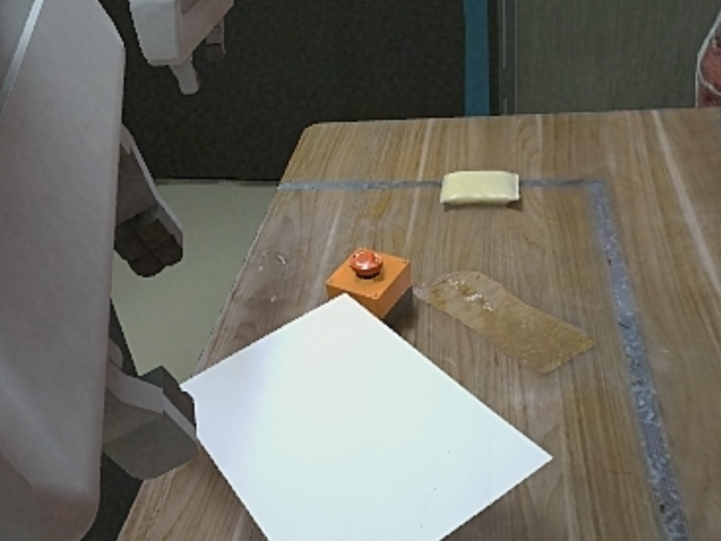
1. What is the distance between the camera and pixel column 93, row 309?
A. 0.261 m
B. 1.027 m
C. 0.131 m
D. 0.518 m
C
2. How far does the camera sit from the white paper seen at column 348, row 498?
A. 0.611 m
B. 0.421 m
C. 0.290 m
A
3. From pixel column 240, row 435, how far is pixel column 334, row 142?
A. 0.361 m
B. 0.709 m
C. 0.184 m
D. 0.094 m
B
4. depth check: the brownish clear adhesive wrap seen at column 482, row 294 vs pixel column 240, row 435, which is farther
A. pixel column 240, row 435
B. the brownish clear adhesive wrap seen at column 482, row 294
B
